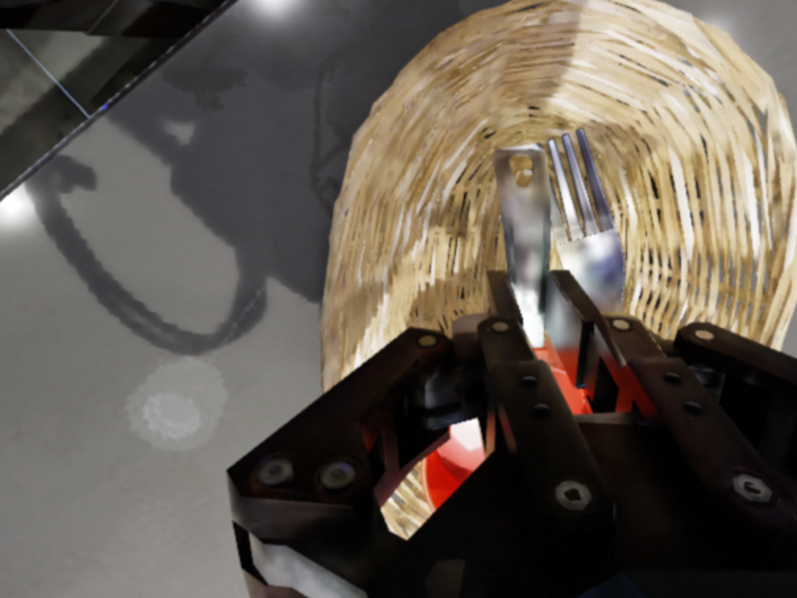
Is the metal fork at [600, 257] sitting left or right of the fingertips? right
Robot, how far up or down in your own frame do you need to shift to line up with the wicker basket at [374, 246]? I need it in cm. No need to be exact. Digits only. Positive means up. 1
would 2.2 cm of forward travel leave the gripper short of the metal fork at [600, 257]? Yep
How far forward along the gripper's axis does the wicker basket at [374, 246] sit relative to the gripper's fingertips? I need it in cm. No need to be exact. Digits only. 2
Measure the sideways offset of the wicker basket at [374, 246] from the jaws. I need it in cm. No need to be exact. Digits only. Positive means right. -5
